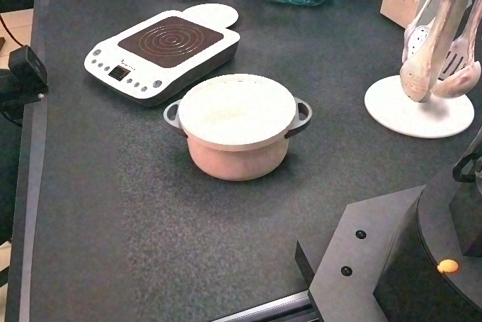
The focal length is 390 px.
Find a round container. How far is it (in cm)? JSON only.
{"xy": [257, 132], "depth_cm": 44.5}
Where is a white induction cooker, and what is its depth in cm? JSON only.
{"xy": [161, 51], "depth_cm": 51.6}
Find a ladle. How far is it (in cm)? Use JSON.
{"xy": [461, 78], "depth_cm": 38.4}
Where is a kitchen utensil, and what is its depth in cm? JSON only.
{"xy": [419, 71], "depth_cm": 40.3}
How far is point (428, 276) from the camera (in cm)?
20.0
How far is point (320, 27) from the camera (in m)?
0.611
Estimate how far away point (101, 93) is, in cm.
51.9
